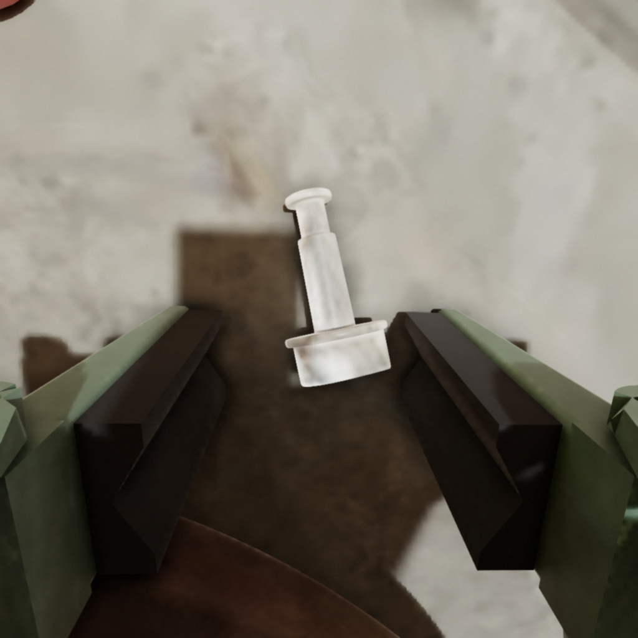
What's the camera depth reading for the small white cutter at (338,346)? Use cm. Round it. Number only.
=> 8
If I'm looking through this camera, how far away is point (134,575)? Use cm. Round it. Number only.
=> 6
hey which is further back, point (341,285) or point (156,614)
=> point (341,285)
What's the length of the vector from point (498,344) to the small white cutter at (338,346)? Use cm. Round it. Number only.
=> 3
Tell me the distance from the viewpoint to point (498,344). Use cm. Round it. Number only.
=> 7
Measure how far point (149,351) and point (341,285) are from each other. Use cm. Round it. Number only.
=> 4
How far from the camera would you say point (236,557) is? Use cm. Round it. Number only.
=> 7
